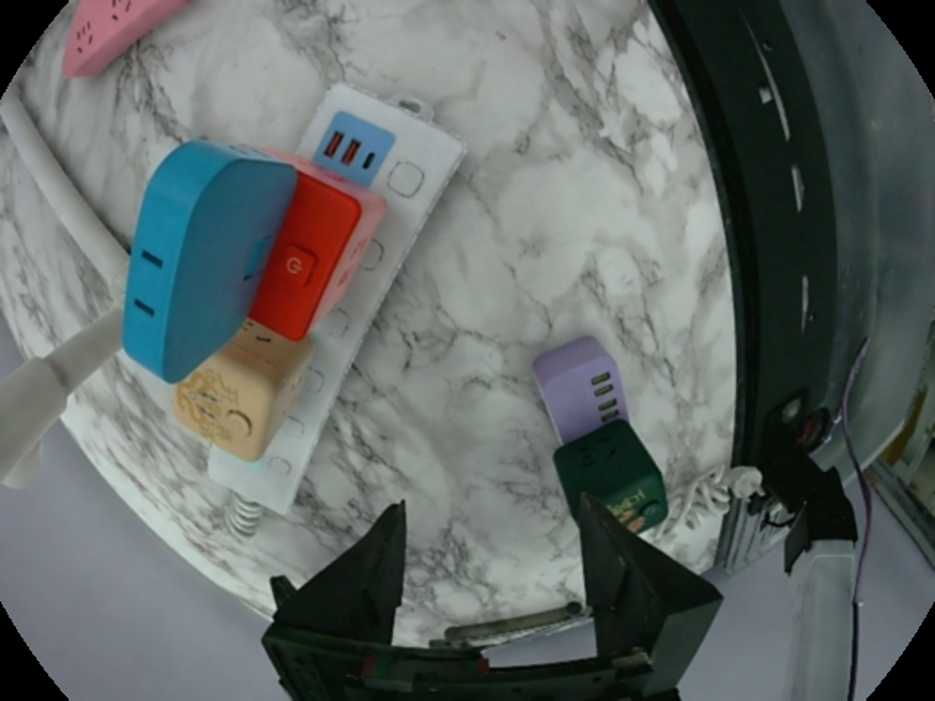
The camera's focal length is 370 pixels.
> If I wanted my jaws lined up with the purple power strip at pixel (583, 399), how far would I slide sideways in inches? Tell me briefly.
I'd say 2.4 inches right.
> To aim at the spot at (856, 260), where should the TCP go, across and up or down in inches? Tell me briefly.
Approximately 15.2 inches right and 6.6 inches up.
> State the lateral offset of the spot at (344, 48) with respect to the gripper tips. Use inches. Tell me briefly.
Close to 3.2 inches left.
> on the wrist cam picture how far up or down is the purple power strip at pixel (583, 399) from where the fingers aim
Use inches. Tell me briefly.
Should be 1.7 inches up.
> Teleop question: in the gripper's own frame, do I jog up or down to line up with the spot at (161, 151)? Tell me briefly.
Shift up.
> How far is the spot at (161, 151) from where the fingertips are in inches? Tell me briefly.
roughly 12.1 inches
